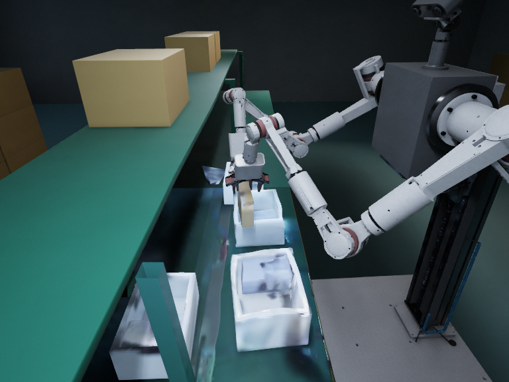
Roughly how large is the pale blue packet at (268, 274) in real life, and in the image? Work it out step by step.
Physical size ≈ 16.0 cm
Endpoints: (241, 277), (292, 273)
Apparent size = √((292 - 241)² + (277 - 273)²) = 51 px
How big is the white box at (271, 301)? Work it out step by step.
Physical size ≈ 29.7 cm
Endpoints: (267, 249), (275, 347)
Apparent size = √((275 - 267)² + (347 - 249)²) = 98 px
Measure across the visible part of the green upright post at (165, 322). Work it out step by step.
Physical size ≈ 5.2 cm
Endpoints: (151, 326), (178, 319)
Apparent size = √((178 - 151)² + (326 - 319)²) = 28 px
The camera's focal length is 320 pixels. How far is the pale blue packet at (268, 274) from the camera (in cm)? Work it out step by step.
Distance = focal length · physical size / apparent size = 320 · 16.0 / 51 = 100.4 cm
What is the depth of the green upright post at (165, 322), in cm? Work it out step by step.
Distance = focal length · physical size / apparent size = 320 · 5.2 / 28 = 59.4 cm
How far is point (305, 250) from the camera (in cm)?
243.6
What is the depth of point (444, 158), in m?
0.651
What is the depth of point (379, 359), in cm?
124.3
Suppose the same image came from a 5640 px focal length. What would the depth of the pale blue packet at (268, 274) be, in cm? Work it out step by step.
Distance = focal length · physical size / apparent size = 5640 · 16.0 / 51 = 1769.4 cm
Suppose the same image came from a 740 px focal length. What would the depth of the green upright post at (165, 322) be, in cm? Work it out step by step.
Distance = focal length · physical size / apparent size = 740 · 5.2 / 28 = 137.4 cm
